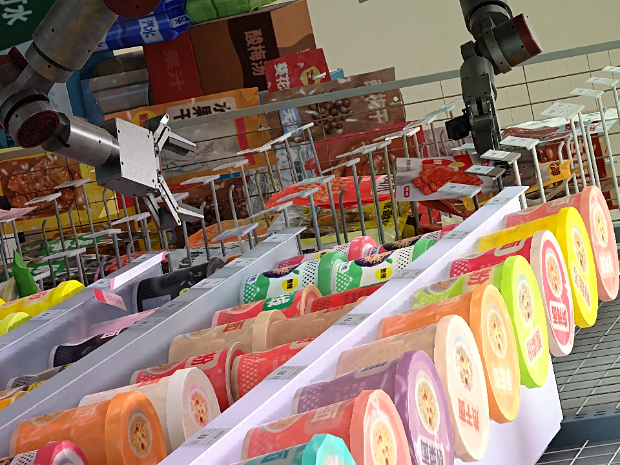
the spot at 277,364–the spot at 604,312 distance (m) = 1.48
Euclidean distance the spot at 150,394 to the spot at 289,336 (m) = 0.27
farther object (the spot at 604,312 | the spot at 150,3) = spot at 604,312
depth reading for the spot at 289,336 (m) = 2.86
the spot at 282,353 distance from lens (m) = 2.73
